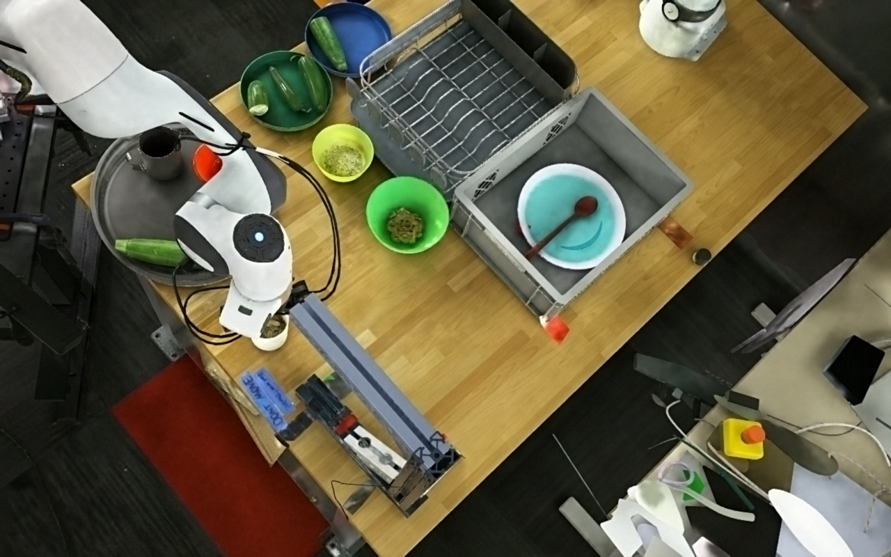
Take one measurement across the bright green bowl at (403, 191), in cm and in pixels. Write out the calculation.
Real size ~ 15.2 cm
Edges: (372, 232), (443, 196)
Size in the image = sqrt((443 - 372)**2 + (232 - 196)**2) = 80 px
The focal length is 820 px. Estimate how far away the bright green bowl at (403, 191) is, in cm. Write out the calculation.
Depth = focal length * real size / size in the image = 820 * 15.2 / 80 = 155.8 cm
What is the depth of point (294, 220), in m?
1.587
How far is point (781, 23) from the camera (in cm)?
204.3
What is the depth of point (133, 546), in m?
2.024
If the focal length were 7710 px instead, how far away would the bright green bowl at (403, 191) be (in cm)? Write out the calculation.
Depth = focal length * real size / size in the image = 7710 * 15.2 / 80 = 1464.9 cm
